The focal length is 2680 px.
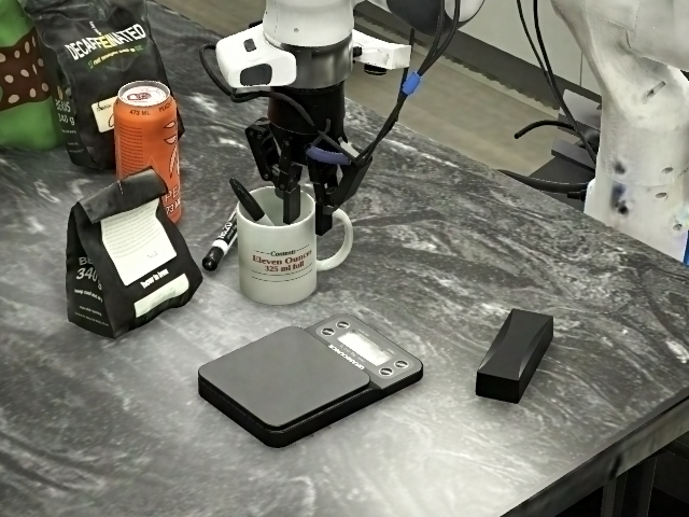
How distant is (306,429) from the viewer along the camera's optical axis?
255.1 centimetres

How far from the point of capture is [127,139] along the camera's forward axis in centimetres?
280.1

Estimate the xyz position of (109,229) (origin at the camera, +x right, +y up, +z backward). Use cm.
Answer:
(-23.6, 2.9, -268.8)

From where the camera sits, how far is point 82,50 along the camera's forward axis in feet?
9.62

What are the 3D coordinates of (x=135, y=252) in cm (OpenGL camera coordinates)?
(-21.2, 0.6, -271.4)

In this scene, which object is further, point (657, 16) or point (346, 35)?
point (657, 16)

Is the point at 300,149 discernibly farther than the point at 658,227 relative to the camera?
No

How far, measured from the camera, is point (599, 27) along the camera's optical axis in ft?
9.66

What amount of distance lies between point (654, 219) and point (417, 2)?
24.20 inches

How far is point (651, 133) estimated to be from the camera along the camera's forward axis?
2.97m

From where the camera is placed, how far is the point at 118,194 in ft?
8.79

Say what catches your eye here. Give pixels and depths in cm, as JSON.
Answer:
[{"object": "black oblong block", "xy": [497, 383], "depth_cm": 259.9}, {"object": "small black pouch", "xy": [107, 254], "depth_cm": 268.3}, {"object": "digital scale", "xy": [303, 382], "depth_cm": 258.6}, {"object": "white marker", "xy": [230, 236], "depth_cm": 283.5}]

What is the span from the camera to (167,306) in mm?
2733

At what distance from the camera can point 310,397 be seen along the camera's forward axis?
2.56 meters

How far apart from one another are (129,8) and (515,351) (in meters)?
0.65

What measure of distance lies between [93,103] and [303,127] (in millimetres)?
401

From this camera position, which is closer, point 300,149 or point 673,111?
point 300,149
